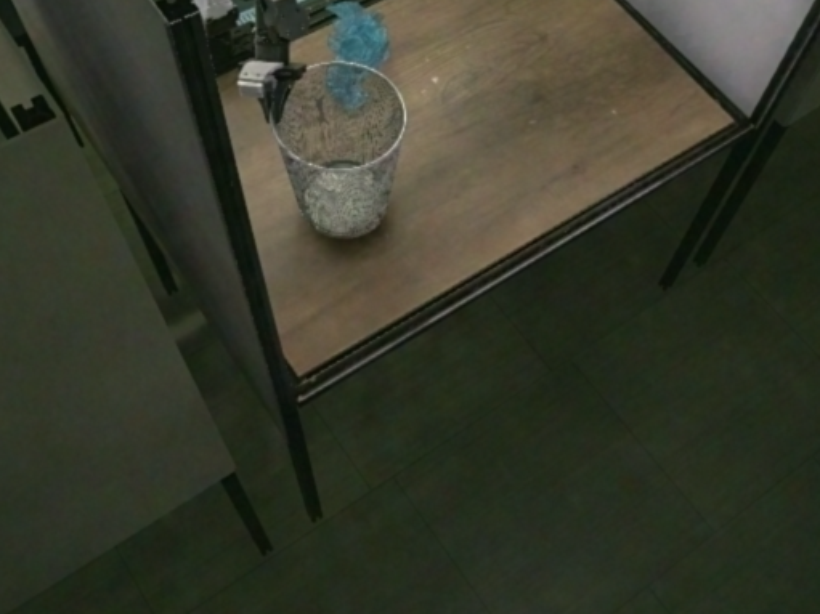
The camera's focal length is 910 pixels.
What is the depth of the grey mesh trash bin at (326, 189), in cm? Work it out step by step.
Real size ≈ 22.8 cm
Edges: (285, 168), (407, 125)
Size in the image = √((407 - 285)² + (168 - 125)²) = 129 px
Depth = focal length · real size / size in the image = 910 · 22.8 / 129 = 160.8 cm
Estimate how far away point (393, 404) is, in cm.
247.3
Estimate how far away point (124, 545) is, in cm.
226.5
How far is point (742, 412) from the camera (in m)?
2.522
